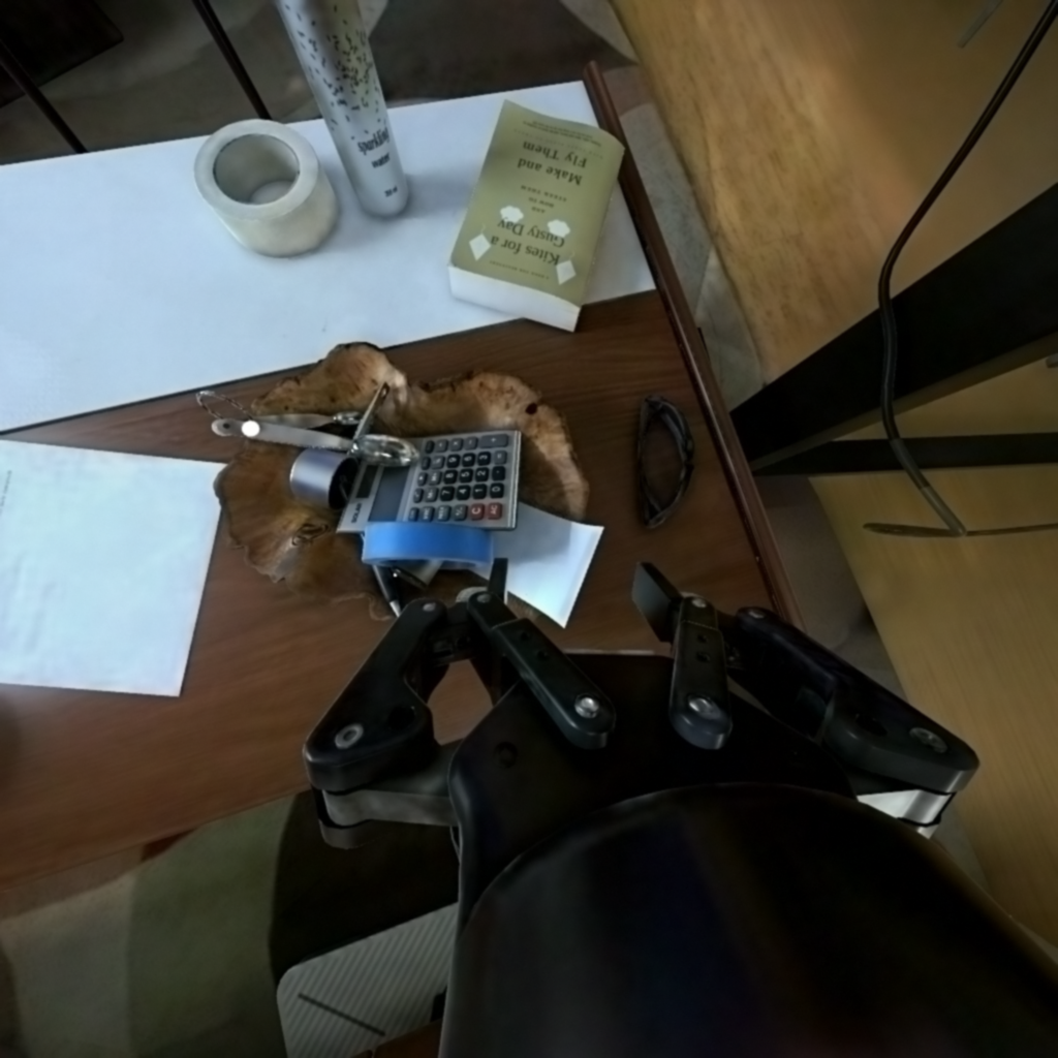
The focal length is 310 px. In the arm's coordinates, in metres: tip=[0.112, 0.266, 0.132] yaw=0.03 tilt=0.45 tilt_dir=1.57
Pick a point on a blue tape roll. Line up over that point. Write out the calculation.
Blue tape roll: pixel (387, 549)
Spot straight below the gripper: (548, 569)
Error right in the picture ≈ -0.113 m
Error up in the picture ≈ 0.010 m
Picture right, in the arm's axes = (cos(yaw), sin(yaw)) = (cos(0.03), sin(0.03)) = (1.000, 0.030)
Picture up, in the arm's axes = (-sin(yaw), cos(yaw)) = (-0.030, 1.000)
Move = error right * picture right + error up * picture up = -0.113 * (1.000, 0.030) + 0.010 * (-0.030, 1.000) = (-0.113, 0.007) m
New position = tip + move = (0.112, 0.266) + (-0.113, 0.007) = (-0.001, 0.273) m
Length of the move = sqrt((-0.113)^2 + 0.007^2) = 0.113 m
Lined up before the move (within 0.02 m)? 0.113 >= 0.02, so no
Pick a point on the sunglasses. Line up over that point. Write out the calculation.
Sunglasses: pixel (655, 402)
Spot straight below the gripper: (548, 569)
Error right in the picture ≈ 0.107 m
Error up in the picture ≈ 0.168 m
Picture right, in the arm's axes = (cos(yaw), sin(yaw)) = (cos(0.03), sin(0.03)) = (1.000, 0.030)
Picture up, in the arm's axes = (-sin(yaw), cos(yaw)) = (-0.030, 1.000)
Move = error right * picture right + error up * picture up = 0.107 * (1.000, 0.030) + 0.168 * (-0.030, 1.000) = (0.102, 0.171) m
New position = tip + move = (0.112, 0.266) + (0.102, 0.171) = (0.214, 0.437) m
Length of the move = sqrt(0.102^2 + 0.171^2) = 0.199 m
Lined up before the move (within 0.02 m)? 0.199 >= 0.02, so no
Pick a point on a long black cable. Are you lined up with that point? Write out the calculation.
Long black cable: pixel (956, 528)
Spot straight below the gripper: (548, 569)
Error right in the picture ≈ 0.315 m
Error up in the picture ≈ 0.039 m
Picture right, in the arm's axes = (cos(yaw), sin(yaw)) = (cos(0.03), sin(0.03)) = (1.000, 0.030)
Picture up, in the arm's axes = (-sin(yaw), cos(yaw)) = (-0.030, 1.000)
Move = error right * picture right + error up * picture up = 0.315 * (1.000, 0.030) + 0.039 * (-0.030, 1.000) = (0.314, 0.048) m
New position = tip + move = (0.112, 0.266) + (0.314, 0.048) = (0.426, 0.314) m
Length of the move = sqrt(0.314^2 + 0.048^2) = 0.318 m
Lined up (within 0.02 m)? 0.318 >= 0.02, so no
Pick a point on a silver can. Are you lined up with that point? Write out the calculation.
Silver can: pixel (342, 65)
Spot straight below the gripper: (548, 569)
Error right in the picture ≈ -0.174 m
Error up in the picture ≈ 0.382 m
Picture right, in the arm's axes = (cos(yaw), sin(yaw)) = (cos(0.03), sin(0.03)) = (1.000, 0.030)
Picture up, in the arm's axes = (-sin(yaw), cos(yaw)) = (-0.030, 1.000)
Move = error right * picture right + error up * picture up = -0.174 * (1.000, 0.030) + 0.382 * (-0.030, 1.000) = (-0.185, 0.377) m
New position = tip + move = (0.112, 0.266) + (-0.185, 0.377) = (-0.073, 0.643) m
Length of the move = sqrt((-0.185)^2 + 0.377^2) = 0.420 m
Lined up (within 0.02 m)? 0.420 >= 0.02, so no
